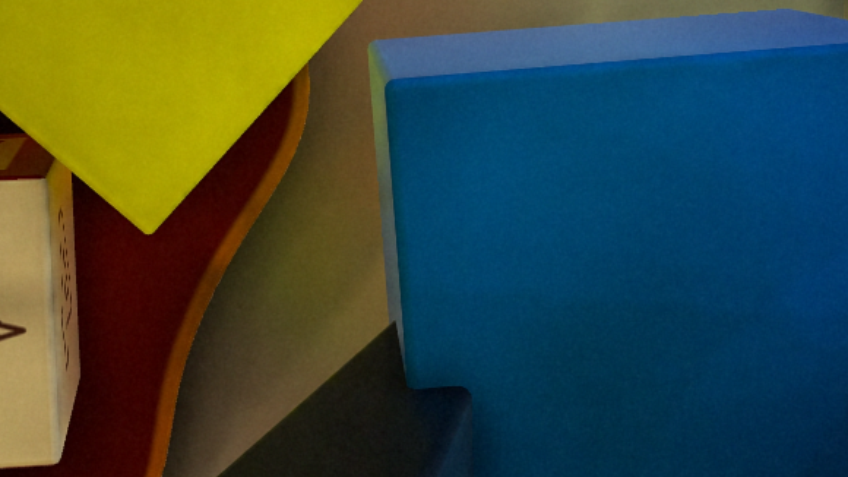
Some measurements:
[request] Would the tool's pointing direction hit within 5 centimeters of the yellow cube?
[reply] yes
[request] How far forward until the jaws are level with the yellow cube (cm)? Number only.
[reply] 5.2
